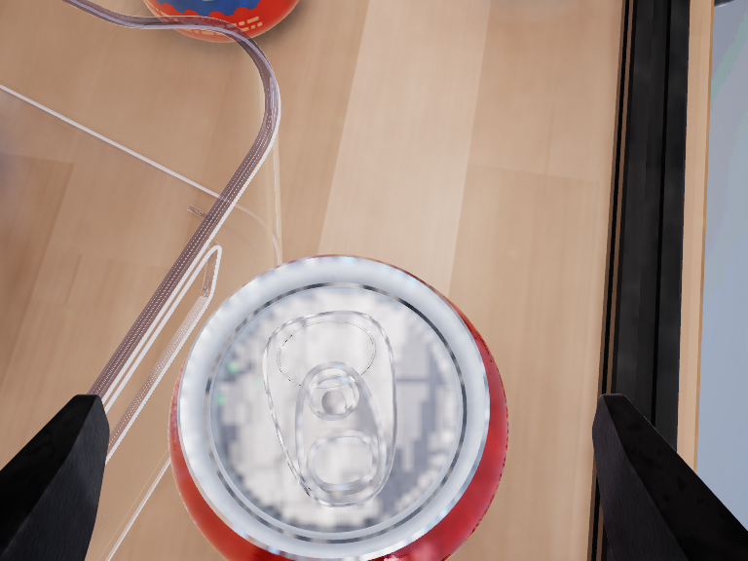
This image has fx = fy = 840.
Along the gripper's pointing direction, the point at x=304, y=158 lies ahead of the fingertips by 6.6 in.
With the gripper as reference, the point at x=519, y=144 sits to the right.
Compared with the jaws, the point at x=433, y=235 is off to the right.
